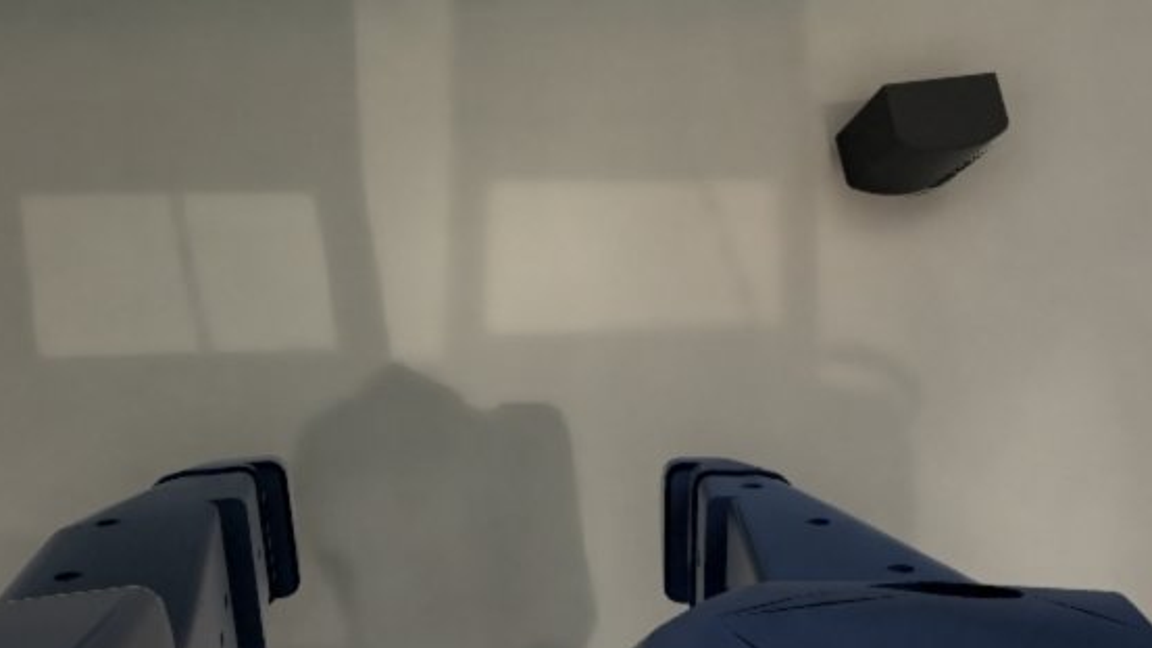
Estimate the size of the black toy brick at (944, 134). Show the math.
True size ≈ 2.3 cm
Edge pixels: (837, 146), (1008, 127)
Size in the image = sqrt((1008 - 837)^2 + (146 - 127)^2) = 172 px
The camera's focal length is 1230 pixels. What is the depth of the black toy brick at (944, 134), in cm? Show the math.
Distance from the camera = focal length * true size / size in the image = 1230 * 2.3 / 172 = 16.4 cm
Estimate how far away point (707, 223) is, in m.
0.16
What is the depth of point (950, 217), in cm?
17.1
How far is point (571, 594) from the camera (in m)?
0.15
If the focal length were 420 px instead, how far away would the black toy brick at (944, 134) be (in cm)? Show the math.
Distance from the camera = focal length * true size / size in the image = 420 * 2.3 / 172 = 5.6 cm
